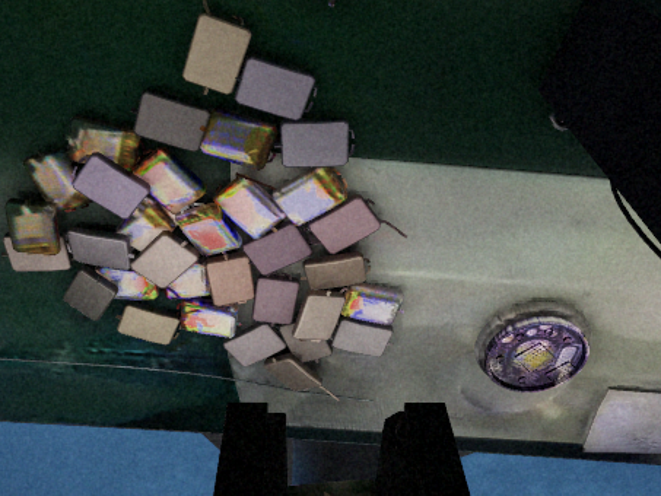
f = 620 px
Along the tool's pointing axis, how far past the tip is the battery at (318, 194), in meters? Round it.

~0.13m

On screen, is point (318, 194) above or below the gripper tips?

above

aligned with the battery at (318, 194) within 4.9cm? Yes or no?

yes

